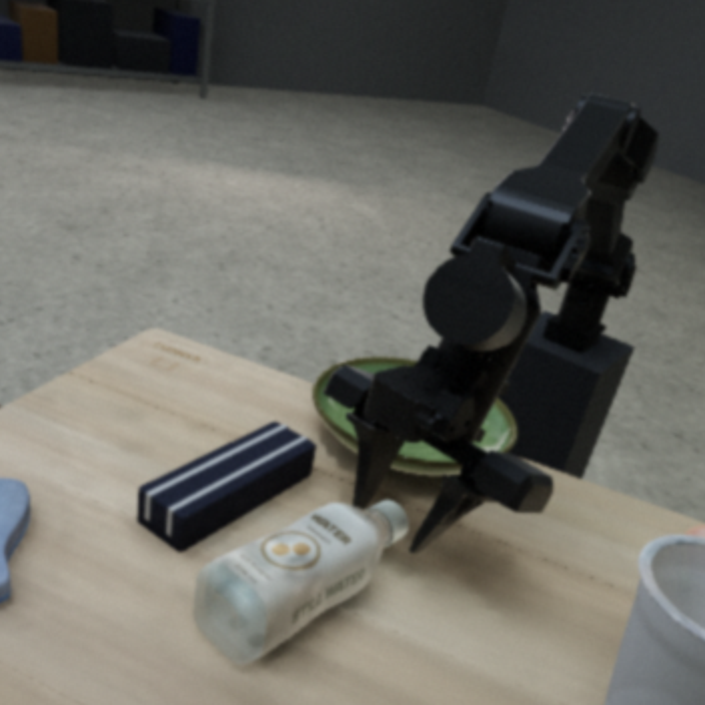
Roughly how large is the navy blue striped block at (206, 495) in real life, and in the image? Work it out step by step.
Actual size ≈ 16.3 cm
Edge pixels: (144, 527), (314, 442)
Size in the image = √((314 - 144)² + (527 - 442)²) = 190 px
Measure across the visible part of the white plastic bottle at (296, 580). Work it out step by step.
Actual size ≈ 6.6 cm
Edge pixels: (266, 535), (319, 614)
Size in the image = √((319 - 266)² + (614 - 535)²) = 95 px
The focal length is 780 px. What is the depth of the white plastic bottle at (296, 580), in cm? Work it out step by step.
Distance from the camera = focal length × actual size / size in the image = 780 × 6.6 / 95 = 54.2 cm
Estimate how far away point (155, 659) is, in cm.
49.5
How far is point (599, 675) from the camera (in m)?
0.548
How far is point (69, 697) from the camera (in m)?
0.461
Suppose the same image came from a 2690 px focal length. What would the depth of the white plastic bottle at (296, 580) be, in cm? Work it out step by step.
Distance from the camera = focal length × actual size / size in the image = 2690 × 6.6 / 95 = 186.9 cm
